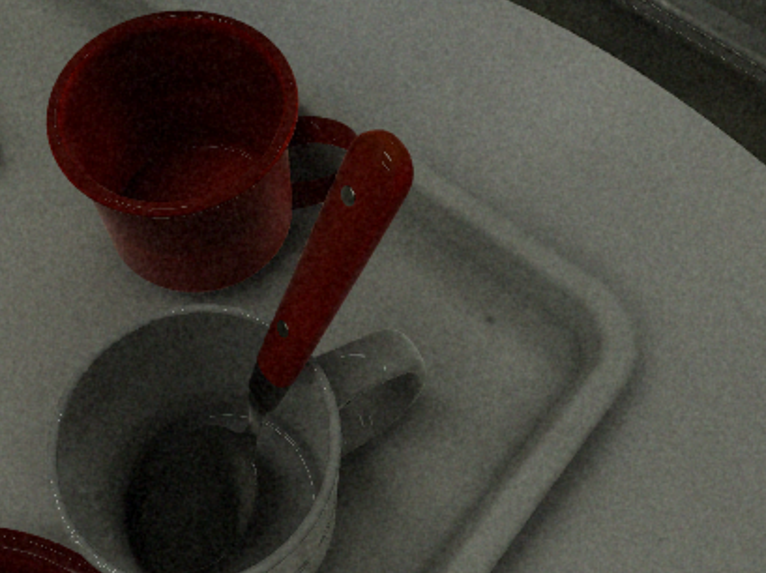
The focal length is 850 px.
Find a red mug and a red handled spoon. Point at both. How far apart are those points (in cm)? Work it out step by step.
Red mug: at (206, 109), depth ≈ 37.2 cm
Red handled spoon: at (197, 497), depth ≈ 29.8 cm
Gap across the image ≈ 14.8 cm
Depth gap = 37.2 - 29.8 = 7.4 cm
Straight-line distance = √(gap across the image² + depth gap²) = √(14.8² + 7.4²) = 16.5 cm
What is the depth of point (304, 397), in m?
0.27
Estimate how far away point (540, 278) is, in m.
0.34
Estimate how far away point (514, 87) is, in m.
0.42
